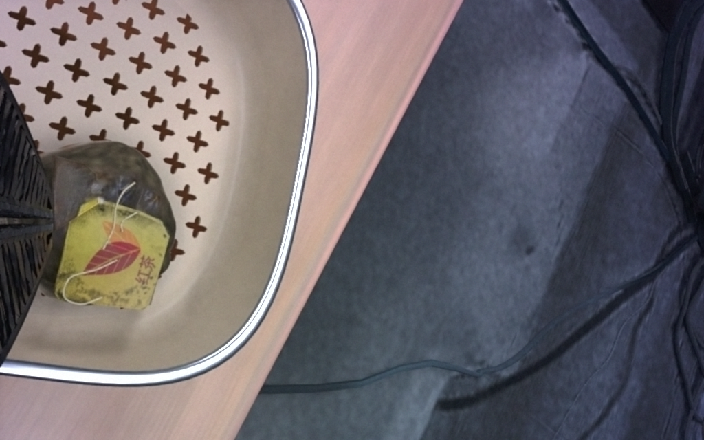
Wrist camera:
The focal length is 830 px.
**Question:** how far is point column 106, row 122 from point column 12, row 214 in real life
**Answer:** 9.2 cm.

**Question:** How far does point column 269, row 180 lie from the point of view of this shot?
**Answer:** 28.0 cm.

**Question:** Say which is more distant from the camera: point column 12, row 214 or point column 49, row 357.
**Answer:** Point column 49, row 357.

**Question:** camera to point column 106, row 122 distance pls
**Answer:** 26.1 cm.

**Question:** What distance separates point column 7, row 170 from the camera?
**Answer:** 16.1 cm.

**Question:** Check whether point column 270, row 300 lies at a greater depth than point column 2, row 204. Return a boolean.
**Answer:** True

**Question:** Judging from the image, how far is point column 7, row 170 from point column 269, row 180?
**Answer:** 12.5 cm.

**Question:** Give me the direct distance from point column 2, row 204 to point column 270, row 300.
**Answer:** 11.7 cm.

